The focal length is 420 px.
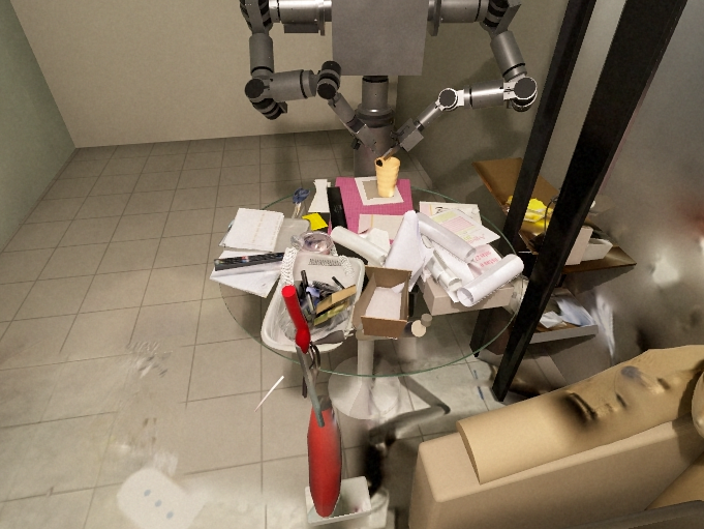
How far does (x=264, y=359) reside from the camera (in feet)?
6.341

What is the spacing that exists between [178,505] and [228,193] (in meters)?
2.174

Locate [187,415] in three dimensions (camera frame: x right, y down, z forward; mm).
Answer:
(-677, 622, 1712)

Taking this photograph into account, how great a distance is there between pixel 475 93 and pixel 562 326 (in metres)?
0.892

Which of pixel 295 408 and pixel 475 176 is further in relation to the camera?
pixel 475 176

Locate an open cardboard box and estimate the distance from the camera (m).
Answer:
[383, 305], 1.168 m

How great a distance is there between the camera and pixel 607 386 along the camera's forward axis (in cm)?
105.0

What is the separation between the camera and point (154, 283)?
92.09 inches

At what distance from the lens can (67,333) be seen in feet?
6.725

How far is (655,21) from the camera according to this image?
0.901m

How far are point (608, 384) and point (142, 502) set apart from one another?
60.35 inches

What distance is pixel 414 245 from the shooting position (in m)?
1.131

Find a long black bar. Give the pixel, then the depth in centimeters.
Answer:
[335, 216], 151.1 centimeters

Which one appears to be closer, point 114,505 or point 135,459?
point 114,505

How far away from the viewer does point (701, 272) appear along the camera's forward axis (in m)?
1.188

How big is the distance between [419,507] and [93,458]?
1.234 meters

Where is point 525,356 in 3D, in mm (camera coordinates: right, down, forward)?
(808, 429, 1952)

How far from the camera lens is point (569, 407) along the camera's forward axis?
1042 millimetres

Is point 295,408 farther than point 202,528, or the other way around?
point 295,408

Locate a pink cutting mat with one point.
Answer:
[353,193]

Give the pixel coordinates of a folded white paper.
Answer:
(406, 237)
